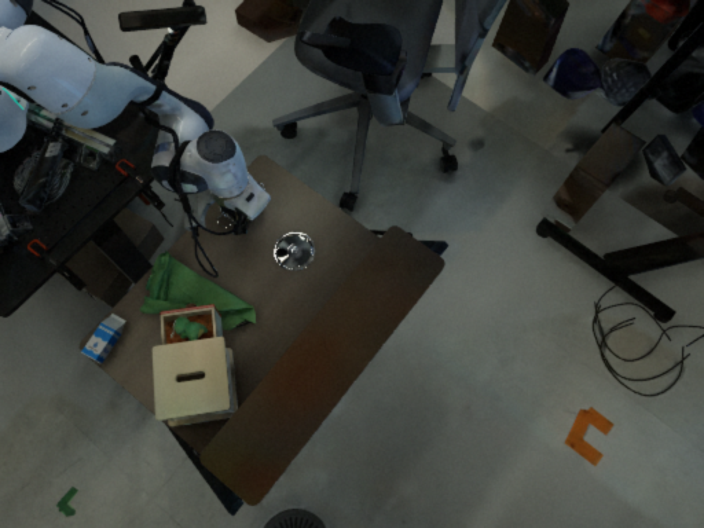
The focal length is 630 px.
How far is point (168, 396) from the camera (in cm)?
125.2
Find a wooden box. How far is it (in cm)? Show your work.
Location: (211, 358)
Edge pixels: (186, 305), (197, 423)
Apparent span = sqrt((197 - 186)**2 + (423 - 305)**2) = 119 px
Real span ~ 25.3 cm
Distance = focal length * real span / apparent span = 630 * 25.3 / 119 = 133.9 cm
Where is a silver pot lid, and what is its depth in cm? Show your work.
Location: (292, 252)
Edge pixels: (273, 250), (314, 250)
Apparent span = 314 - 273 = 41 px
Real span ~ 9.6 cm
Distance = focal length * real span / apparent span = 630 * 9.6 / 41 = 147.5 cm
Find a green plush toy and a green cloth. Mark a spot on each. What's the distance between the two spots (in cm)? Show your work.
Green plush toy: at (197, 332), depth ~ 130.5 cm
Green cloth: at (173, 285), depth ~ 142.7 cm
Offset across the image ~ 12.5 cm
Depth offset = 142.7 - 130.5 = 12.2 cm
Distance = sqrt(offset across the image**2 + depth offset**2) = sqrt(12.5**2 + 12.2**2) = 17.5 cm
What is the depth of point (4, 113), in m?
1.397
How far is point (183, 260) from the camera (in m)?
1.469
